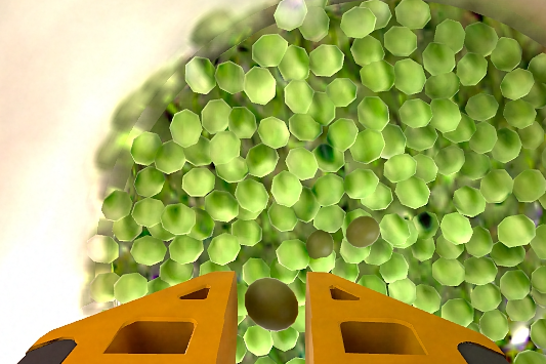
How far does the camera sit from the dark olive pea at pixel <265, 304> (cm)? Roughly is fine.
9 cm

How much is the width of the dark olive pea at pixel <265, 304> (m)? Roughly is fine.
0.01 m

